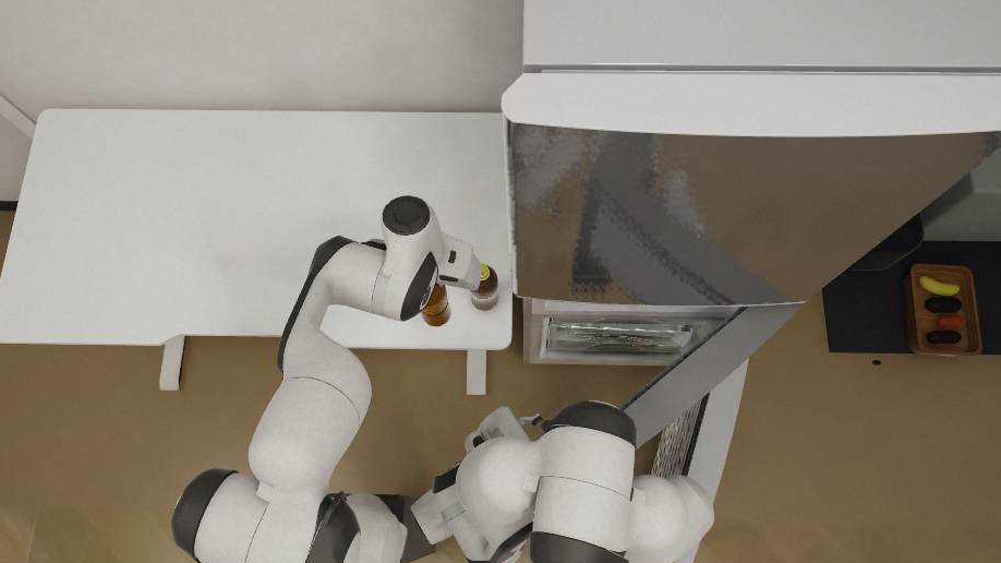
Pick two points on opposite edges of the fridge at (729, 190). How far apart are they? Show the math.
True span: about 54.7 cm
Edge pixels: (506, 189), (944, 192)
Span in pixels = sqrt((944 - 506)^2 + (192 - 189)^2) = 438 px
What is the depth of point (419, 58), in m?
1.757
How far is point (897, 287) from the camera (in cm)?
253.2
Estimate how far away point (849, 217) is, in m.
1.037
